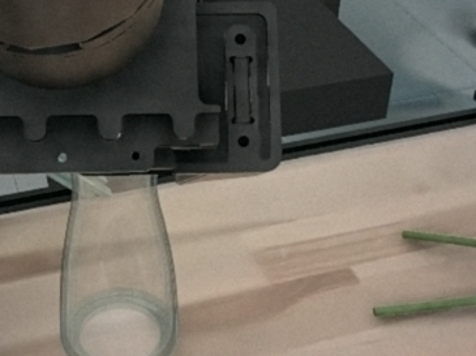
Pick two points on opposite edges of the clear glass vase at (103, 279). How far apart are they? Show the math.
Actual span ≈ 5.3 cm
Opposite edges: (59, 279), (176, 279)
Span in the image = 176 - 59 = 117 px
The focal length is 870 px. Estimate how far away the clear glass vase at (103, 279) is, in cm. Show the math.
Depth = focal length · actual span / span in the image = 870 · 5.3 / 117 = 39.4 cm
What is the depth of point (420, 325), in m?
0.442
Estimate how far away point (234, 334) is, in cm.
43.7
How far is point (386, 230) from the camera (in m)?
0.502
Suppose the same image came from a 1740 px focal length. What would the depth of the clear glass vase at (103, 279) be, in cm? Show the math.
Depth = focal length · actual span / span in the image = 1740 · 5.3 / 117 = 78.8 cm
